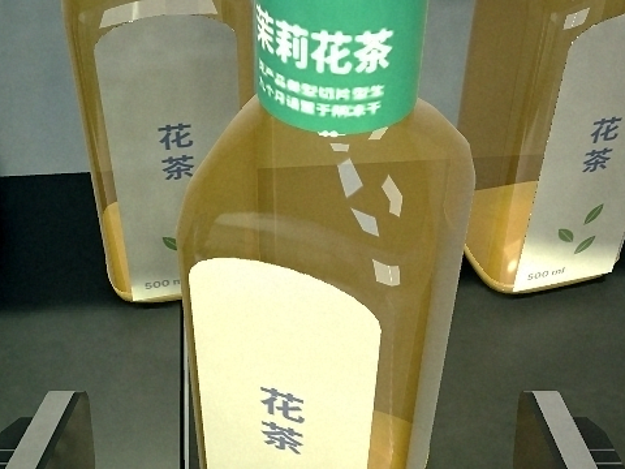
How far does the camera sit from the spot at pixel (331, 56)?
About 6.0 in from the camera.
Which of the spot at pixel (621, 69) and the spot at pixel (317, 387) is at the front, depth-wise?
The closer one is the spot at pixel (317, 387).
How far apart are the spot at pixel (331, 56) and the spot at pixel (317, 387) in real space, point to point?
Around 2.9 in, point to point.
the spot at pixel (12, 177) or the spot at pixel (139, 218) nearer to camera
I'd say the spot at pixel (139, 218).
Checking: how far is the spot at pixel (597, 280) from my camera right now?
It's about 13.5 in away.
For this image, determine the depth of the spot at pixel (137, 452).
About 10.9 in from the camera.
The spot at pixel (12, 177) is how far from the spot at pixel (139, 218)?
My estimate is 4.8 in.
Between the spot at pixel (621, 69) and the spot at pixel (597, 280), how far is it?
Looks like 4.0 in.
